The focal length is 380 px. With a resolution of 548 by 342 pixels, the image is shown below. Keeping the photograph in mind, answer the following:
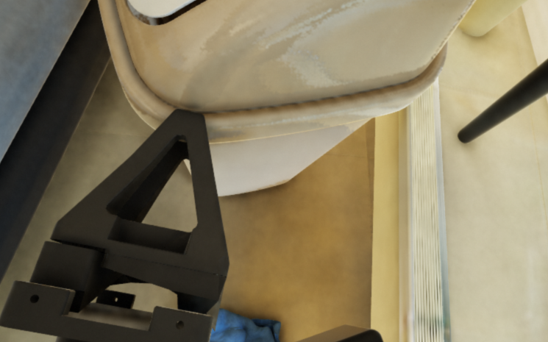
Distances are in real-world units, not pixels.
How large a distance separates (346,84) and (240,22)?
67 millimetres

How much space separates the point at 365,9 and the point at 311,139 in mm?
136

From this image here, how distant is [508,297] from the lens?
0.378 meters

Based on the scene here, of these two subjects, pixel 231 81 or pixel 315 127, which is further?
pixel 315 127

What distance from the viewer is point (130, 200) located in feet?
0.629

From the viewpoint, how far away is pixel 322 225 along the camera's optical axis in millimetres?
463

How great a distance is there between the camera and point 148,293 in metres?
0.403

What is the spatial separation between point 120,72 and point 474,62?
45.1cm

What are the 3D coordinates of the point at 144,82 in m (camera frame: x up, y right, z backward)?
(0.044, -0.065, -0.189)

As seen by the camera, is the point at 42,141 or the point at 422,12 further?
the point at 42,141

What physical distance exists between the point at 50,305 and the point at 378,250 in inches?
15.18

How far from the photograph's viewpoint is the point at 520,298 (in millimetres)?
379

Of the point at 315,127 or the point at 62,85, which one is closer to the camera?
the point at 315,127

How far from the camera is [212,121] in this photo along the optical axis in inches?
7.34

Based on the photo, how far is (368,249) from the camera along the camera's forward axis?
1.518 feet

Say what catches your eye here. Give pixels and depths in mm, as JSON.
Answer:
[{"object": "furniture", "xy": [538, 80], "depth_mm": 326}]

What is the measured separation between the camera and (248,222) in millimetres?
449

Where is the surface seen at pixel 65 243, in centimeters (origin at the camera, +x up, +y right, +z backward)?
(-2.8, -8.1, -14.6)
